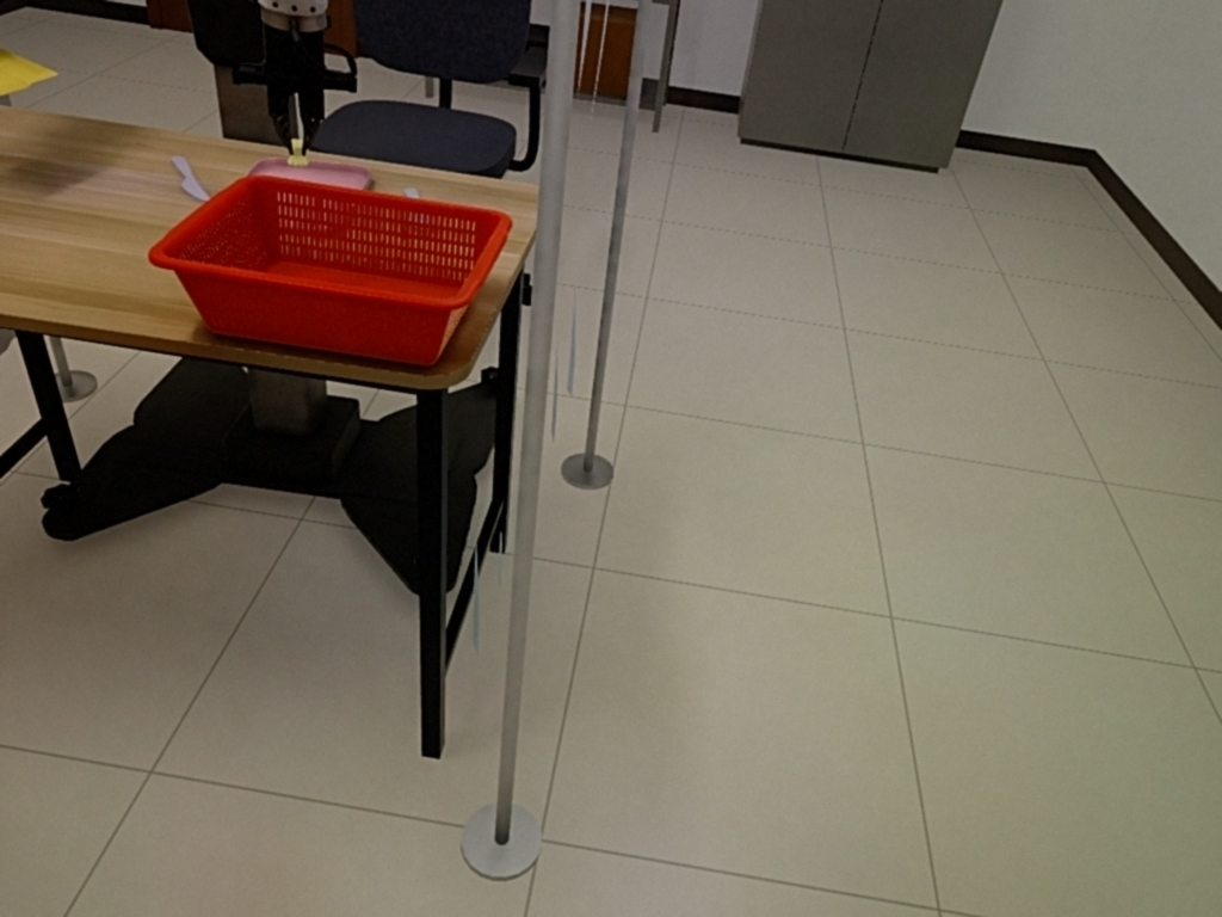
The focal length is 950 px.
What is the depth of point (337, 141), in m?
2.289
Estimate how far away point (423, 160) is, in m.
2.252
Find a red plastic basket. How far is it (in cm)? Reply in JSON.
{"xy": [424, 319], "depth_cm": 100.3}
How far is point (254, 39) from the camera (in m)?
1.455
